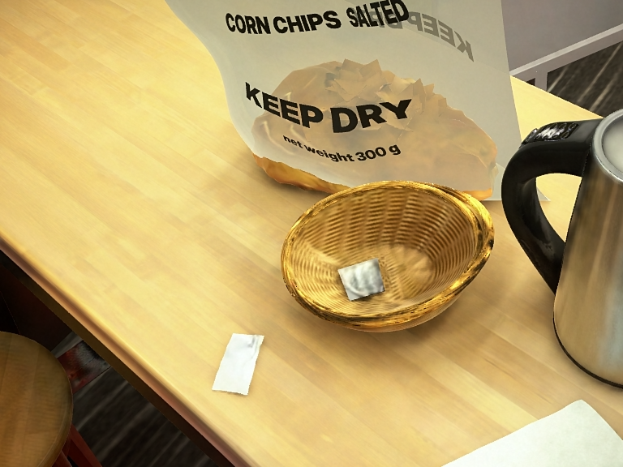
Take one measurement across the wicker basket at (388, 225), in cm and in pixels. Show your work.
Physical span: about 18.8 cm
Opposite edges: (290, 278), (475, 217)
Span in pixels = sqrt((475 - 290)^2 + (278 - 217)^2) = 195 px
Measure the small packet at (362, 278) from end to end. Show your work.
Physical span: about 3.8 cm
Opposite edges: (343, 284), (381, 274)
Span in pixels = sqrt((381 - 343)^2 + (284 - 274)^2) = 39 px
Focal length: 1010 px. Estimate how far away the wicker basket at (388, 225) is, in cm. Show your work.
Depth = focal length * physical span / span in pixels = 1010 * 18.8 / 195 = 97.4 cm
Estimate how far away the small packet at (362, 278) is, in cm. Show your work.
Depth = focal length * physical span / span in pixels = 1010 * 3.8 / 39 = 98.4 cm
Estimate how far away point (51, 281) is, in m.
1.084
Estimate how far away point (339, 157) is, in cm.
105.6
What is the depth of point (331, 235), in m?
1.025
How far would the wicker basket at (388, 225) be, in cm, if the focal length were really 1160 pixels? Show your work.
Depth = focal length * physical span / span in pixels = 1160 * 18.8 / 195 = 111.8 cm
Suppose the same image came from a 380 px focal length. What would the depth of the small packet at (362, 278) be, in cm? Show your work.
Depth = focal length * physical span / span in pixels = 380 * 3.8 / 39 = 37.0 cm
